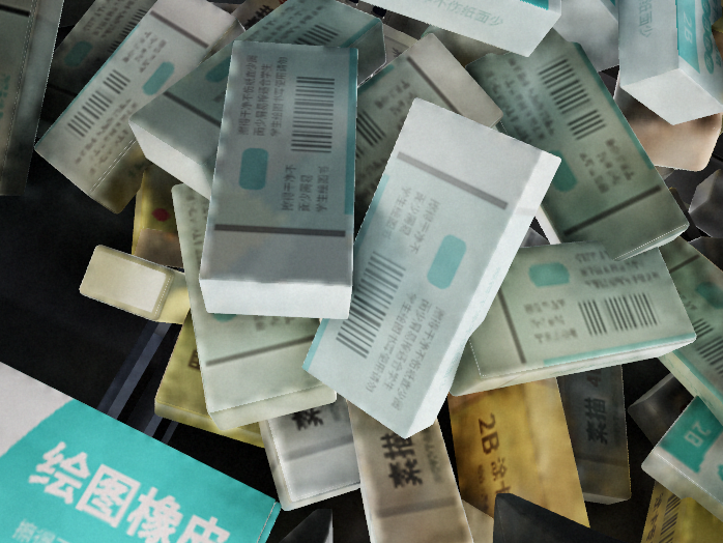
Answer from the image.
Input: Need depth of point [202, 158] from the camera. Reply in plain English.
Output: Point [202, 158] sits 13.6 centimeters from the camera.
Input: I'm wondering how far point [225, 479] is from point [406, 344]. Reply in plain English.
Output: The 3D distance between point [406, 344] and point [225, 479] comes to 4.7 centimeters.
Input: the depth at point [466, 347]? Reply in plain English.
Output: The camera is separated from point [466, 347] by 12.7 centimeters.
Input: Say the depth of point [222, 524]. Reply in plain English.
Output: In camera coordinates, point [222, 524] has a depth of 13.6 centimeters.
Input: So how far away from us is point [225, 479] in this picture? Reply in plain English.
Output: The camera depth at point [225, 479] is 14.0 centimeters.
Input: Compute the depth of point [406, 344] in camera coordinates. Reply in plain English.
Output: The distance between the lens and point [406, 344] is 12.4 centimeters.
Input: Find the depth of point [290, 439]. Reply in plain English.
Output: The camera depth at point [290, 439] is 14.6 centimeters.
